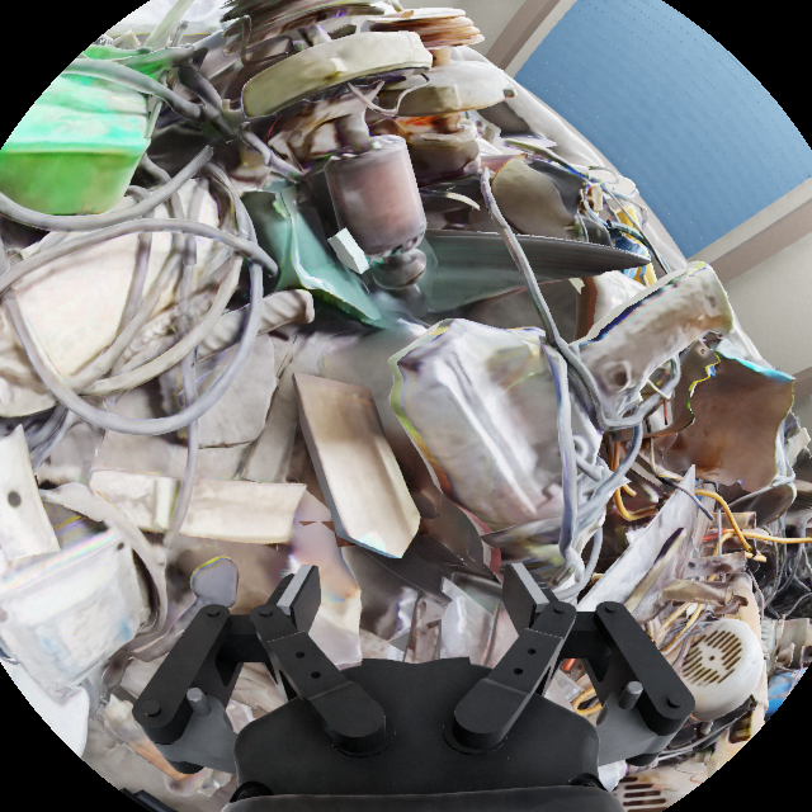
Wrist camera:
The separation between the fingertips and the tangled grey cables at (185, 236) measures 247 millimeters.
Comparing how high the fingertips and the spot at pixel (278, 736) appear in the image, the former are higher.
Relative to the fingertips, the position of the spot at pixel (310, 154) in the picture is higher.
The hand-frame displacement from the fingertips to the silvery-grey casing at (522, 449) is 69 millimeters right, 53 millimeters up and 55 millimeters forward.
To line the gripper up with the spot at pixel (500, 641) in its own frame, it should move 76 millimeters right and 116 millimeters down.
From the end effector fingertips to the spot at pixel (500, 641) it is 158 millimeters.
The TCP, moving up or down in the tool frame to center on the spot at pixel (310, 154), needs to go 301 millimeters up.
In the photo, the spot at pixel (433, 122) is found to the right of the gripper.
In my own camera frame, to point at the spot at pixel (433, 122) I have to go up.
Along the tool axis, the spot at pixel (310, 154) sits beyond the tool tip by 89 millimeters.
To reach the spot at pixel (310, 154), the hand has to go left.
